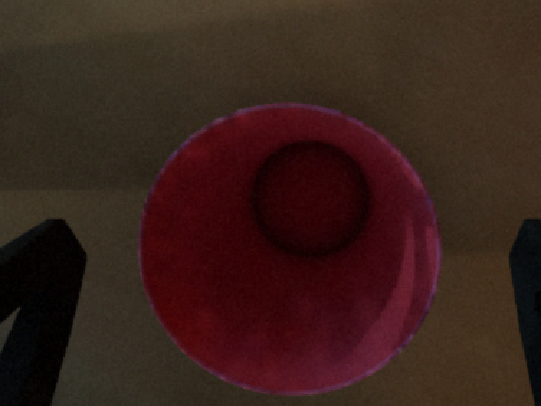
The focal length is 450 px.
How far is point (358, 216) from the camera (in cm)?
19.4
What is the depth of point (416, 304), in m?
0.12
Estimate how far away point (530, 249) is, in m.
0.09
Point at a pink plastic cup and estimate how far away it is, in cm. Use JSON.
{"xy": [252, 244], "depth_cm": 18.2}
